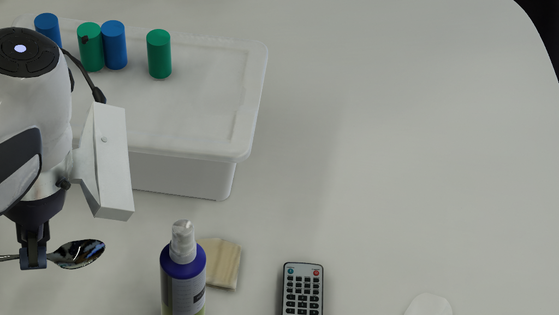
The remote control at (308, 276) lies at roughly 1.33 metres from the camera.
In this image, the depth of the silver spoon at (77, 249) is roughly 1.25 metres.
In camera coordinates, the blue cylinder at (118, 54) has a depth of 1.37 metres.
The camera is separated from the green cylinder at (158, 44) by 1.34 metres.
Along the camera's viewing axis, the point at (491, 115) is 1.54 metres out.
